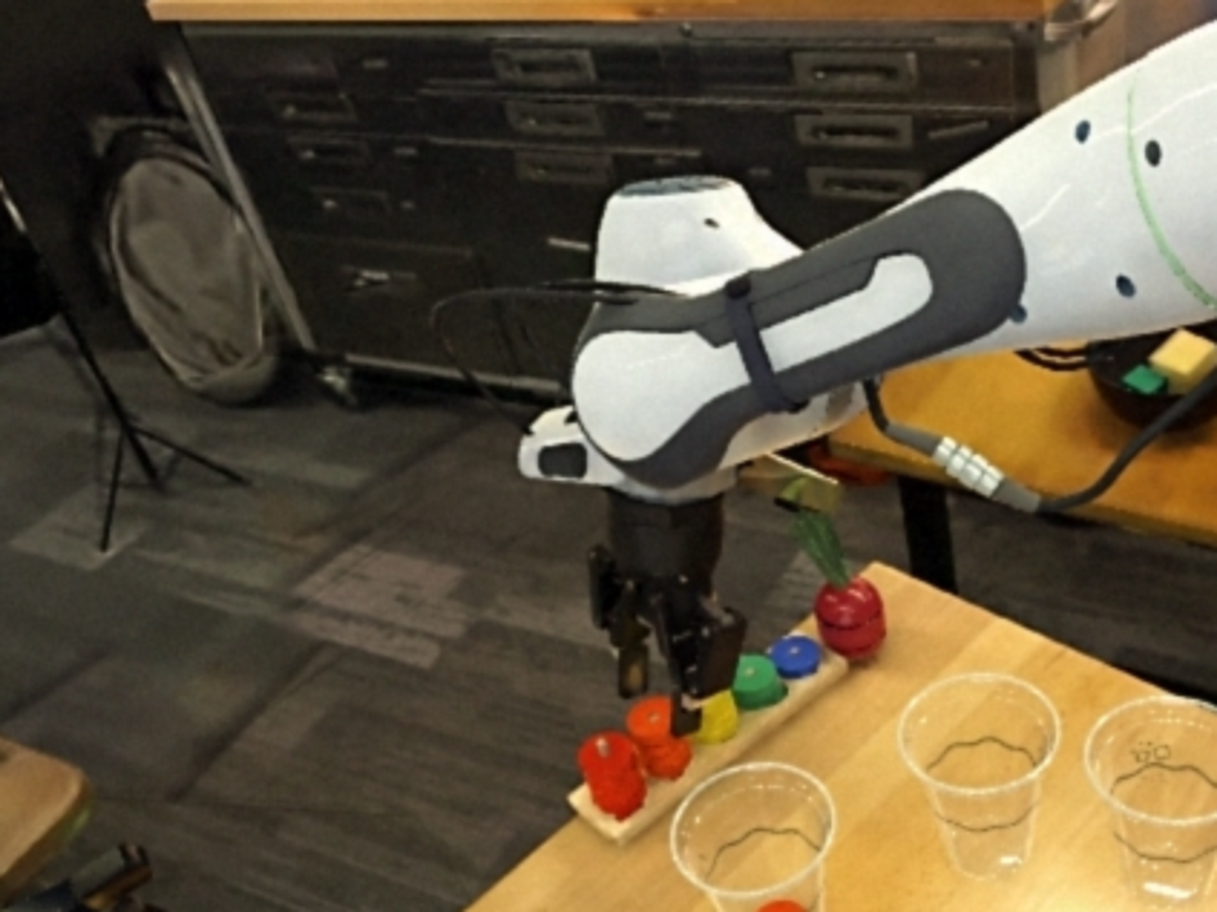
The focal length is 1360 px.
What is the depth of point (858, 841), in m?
0.88
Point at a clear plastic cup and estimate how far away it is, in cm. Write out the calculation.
Pixel: (979, 746)
Endpoints: (947, 854), (994, 673)
Apparent span = √((994 − 947)² + (854 − 673)²) = 187 px
Real span ≈ 11.5 cm
Depth = focal length × real span ÷ apparent span = 1360 × 11.5 ÷ 187 = 83.6 cm
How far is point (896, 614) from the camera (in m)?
1.04
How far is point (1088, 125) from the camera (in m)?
0.54
